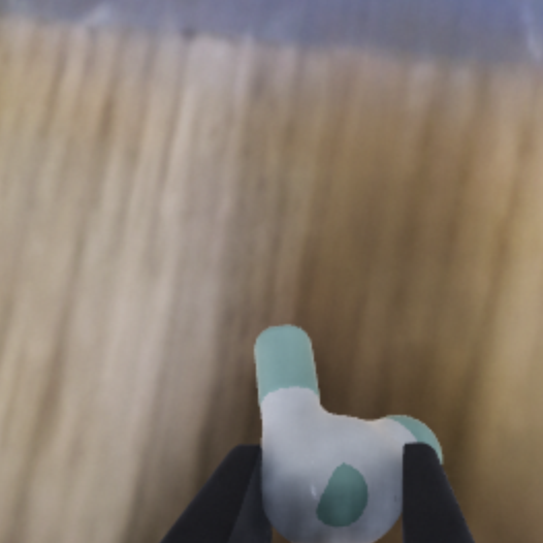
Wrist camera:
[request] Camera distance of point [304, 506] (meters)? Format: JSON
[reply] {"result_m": 0.111}
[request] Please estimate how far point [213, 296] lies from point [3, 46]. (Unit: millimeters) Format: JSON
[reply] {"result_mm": 61}
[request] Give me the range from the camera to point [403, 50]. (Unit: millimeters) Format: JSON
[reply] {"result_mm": 183}
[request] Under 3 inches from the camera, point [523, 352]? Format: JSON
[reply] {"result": false}
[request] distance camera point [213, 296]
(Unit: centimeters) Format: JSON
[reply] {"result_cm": 17.0}
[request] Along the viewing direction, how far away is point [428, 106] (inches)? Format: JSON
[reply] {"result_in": 7.0}
